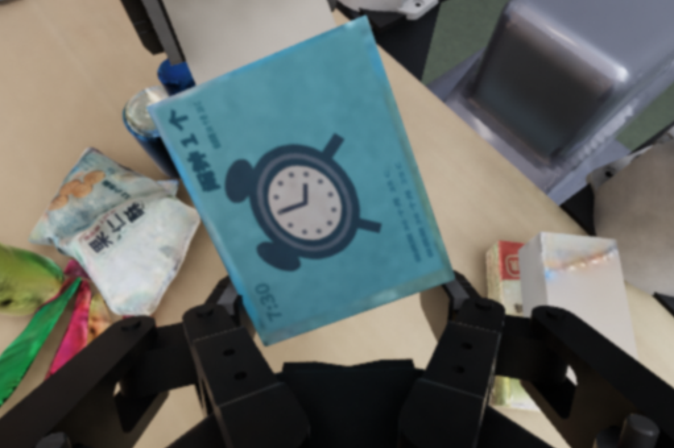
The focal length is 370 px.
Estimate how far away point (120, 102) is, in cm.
46.3
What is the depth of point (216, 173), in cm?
11.2
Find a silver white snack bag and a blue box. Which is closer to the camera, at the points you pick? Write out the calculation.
Silver white snack bag: at (135, 240), depth ≈ 33.7 cm
Blue box: at (363, 229), depth ≈ 11.8 cm
Compare the depths: 11.8 < 33.7
Closer to the camera: blue box
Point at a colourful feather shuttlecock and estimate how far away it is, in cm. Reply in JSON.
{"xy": [16, 361], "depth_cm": 30.8}
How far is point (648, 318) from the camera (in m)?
0.368
